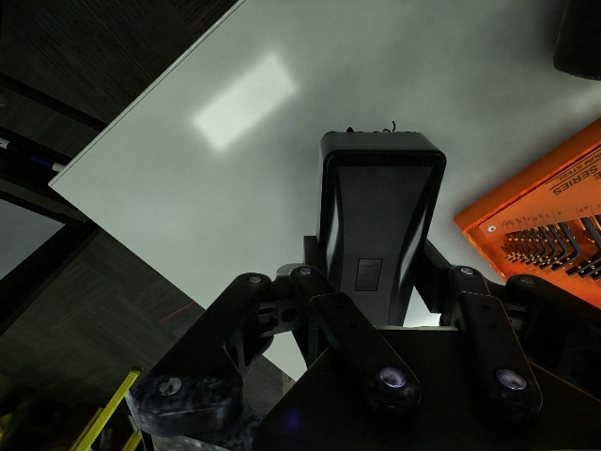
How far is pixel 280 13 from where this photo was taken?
160 millimetres

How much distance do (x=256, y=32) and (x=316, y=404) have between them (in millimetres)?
169

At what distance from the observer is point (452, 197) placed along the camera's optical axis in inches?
8.48

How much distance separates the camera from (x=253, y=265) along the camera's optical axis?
0.813ft

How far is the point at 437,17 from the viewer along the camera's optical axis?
0.160 meters

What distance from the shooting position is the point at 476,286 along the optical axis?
0.111m

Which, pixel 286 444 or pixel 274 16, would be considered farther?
pixel 274 16

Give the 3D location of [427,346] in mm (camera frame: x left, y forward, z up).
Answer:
(-35, 87, -33)

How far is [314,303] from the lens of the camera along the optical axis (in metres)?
0.096

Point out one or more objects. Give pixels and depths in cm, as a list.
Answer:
- marker (38, 158): 71.0 cm

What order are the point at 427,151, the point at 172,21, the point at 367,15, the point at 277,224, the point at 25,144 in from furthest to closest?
the point at 172,21 > the point at 25,144 > the point at 277,224 > the point at 367,15 > the point at 427,151

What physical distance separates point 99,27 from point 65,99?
305 millimetres

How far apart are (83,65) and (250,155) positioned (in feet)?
4.265

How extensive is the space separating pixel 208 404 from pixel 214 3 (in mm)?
1253

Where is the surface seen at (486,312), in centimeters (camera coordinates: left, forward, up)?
(-5.3, 9.0, -2.5)

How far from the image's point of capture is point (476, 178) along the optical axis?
207 millimetres

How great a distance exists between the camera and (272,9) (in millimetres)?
159

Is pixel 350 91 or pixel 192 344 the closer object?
pixel 192 344
